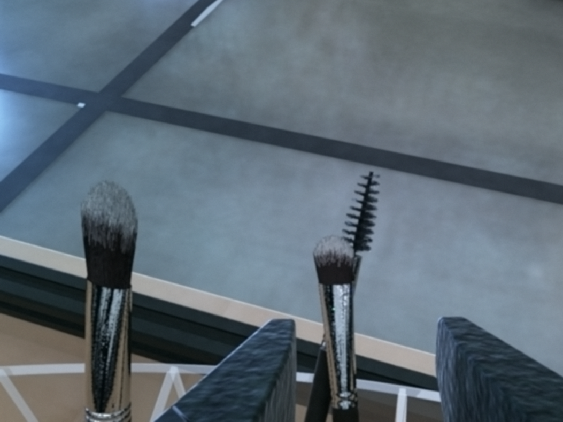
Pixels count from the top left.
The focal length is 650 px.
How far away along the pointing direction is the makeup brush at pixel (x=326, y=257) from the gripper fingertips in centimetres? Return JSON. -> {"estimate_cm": 6.4}
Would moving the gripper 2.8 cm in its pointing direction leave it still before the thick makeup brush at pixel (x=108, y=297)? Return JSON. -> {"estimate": true}
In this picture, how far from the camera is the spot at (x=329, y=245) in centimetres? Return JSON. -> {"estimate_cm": 17.3}
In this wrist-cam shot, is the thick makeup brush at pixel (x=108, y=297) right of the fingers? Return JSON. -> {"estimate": false}
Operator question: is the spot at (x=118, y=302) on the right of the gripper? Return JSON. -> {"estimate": false}
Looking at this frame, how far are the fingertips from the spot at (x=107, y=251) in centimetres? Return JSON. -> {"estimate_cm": 9.4}
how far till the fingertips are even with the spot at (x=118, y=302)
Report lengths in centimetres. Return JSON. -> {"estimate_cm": 6.7}
